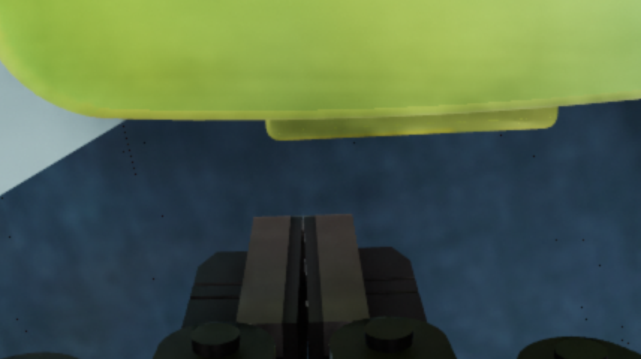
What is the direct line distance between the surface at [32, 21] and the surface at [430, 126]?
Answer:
4.5 centimeters
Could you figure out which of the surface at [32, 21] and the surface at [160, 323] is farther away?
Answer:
The surface at [160, 323]
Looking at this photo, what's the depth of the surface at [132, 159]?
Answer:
19.7 centimeters
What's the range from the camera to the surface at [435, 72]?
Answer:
11.4 centimeters
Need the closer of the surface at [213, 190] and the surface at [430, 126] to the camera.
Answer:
The surface at [430, 126]
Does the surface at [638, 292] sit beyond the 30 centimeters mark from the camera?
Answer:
No
